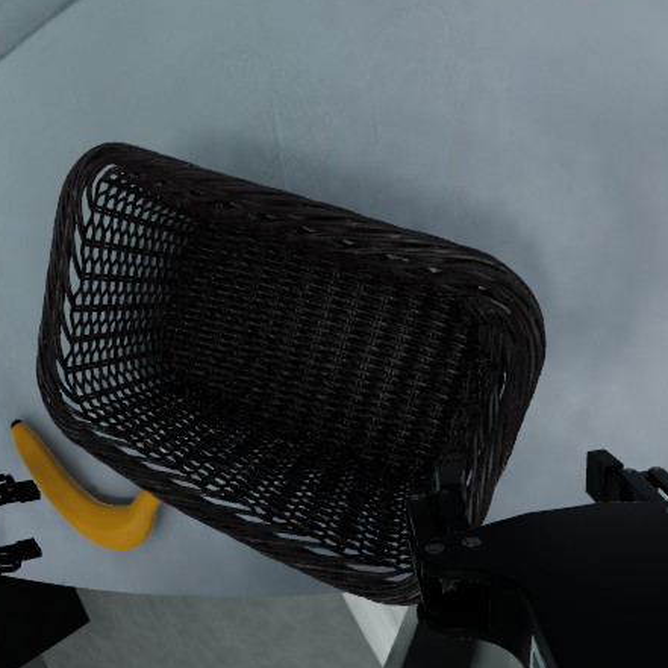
> What's the distance to the spot at pixel 536,243 from the camera position? Use m. Number only.
0.309
> What's the distance to the dark brown basket seen at 317,318 from the camera position? Use m. Number only.
0.355
> Which is nearer to us in this shot, the spot at pixel 483,594 or the spot at pixel 212,28?
spot at pixel 483,594
> Need depth of the yellow banana seen at 82,512 from the camera. Use m. Number only.
0.428
> dist the dark brown basket seen at 317,318 to the yellow banana seen at 82,512? Use m. Number only.
0.289
> Tell me how far it is between the spot at pixel 483,594 and the spot at pixel 153,635. Use m. Number only.
1.745
> Based on this photo, what's the distance between the spot at pixel 311,429 and the spot at pixel 512,358? Use m. Number only.
0.184
